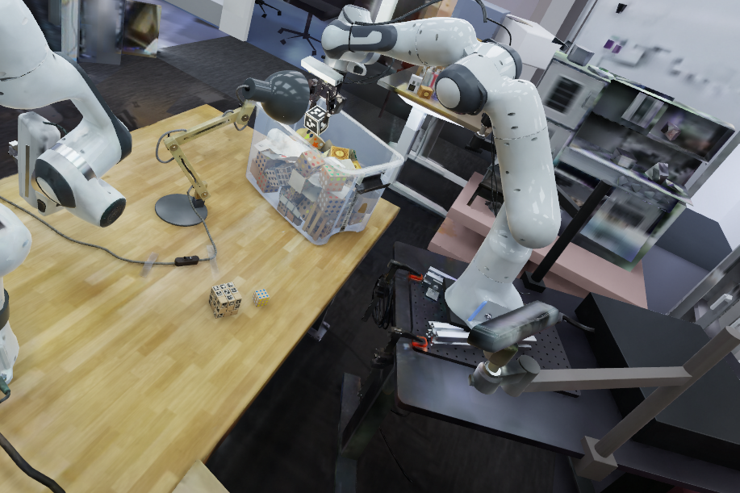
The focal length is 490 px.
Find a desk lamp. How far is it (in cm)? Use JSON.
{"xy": [273, 94], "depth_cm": 131.0}
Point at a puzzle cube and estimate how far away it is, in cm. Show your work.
Position in the image: (230, 301)
Opposite edges: (221, 284), (229, 316)
Apparent span = sqrt((229 - 221)^2 + (316 - 284)^2) = 33 px
Physical span: about 7.9 cm
Depth = focal length * physical span / apparent span = 490 * 7.9 / 33 = 117.3 cm
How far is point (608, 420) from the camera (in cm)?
122.7
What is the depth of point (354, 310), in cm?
237.8
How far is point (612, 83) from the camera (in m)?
2.660
